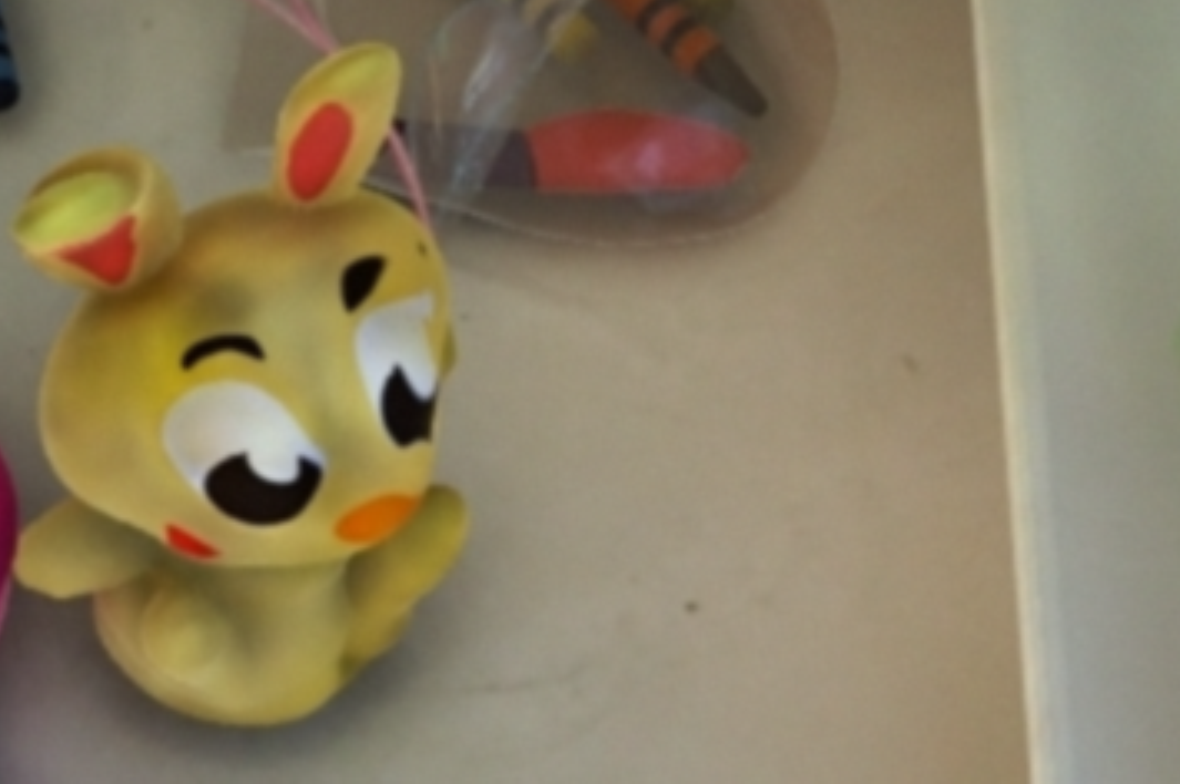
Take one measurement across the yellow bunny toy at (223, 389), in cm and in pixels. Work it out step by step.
Physical size ≈ 5.6 cm
Endpoints: (40, 401), (444, 375)
Size in pixels = √((444 - 40)² + (401 - 375)²) = 405 px
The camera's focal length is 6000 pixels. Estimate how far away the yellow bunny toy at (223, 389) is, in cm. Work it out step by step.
Depth = focal length × physical size / size in pixels = 6000 × 5.6 / 405 = 83.0 cm
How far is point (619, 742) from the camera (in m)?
0.894
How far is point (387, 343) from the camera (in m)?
0.832
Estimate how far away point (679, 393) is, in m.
0.937
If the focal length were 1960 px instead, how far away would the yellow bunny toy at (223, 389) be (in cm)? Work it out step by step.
Depth = focal length × physical size / size in pixels = 1960 × 5.6 / 405 = 27.1 cm
